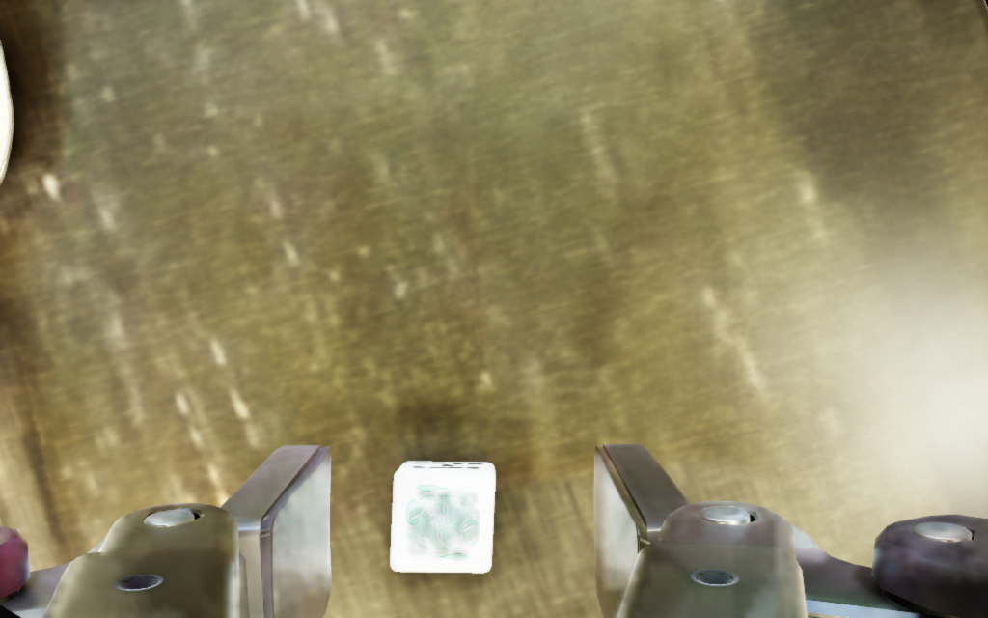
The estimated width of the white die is 0.016 m.
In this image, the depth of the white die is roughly 0.162 m.
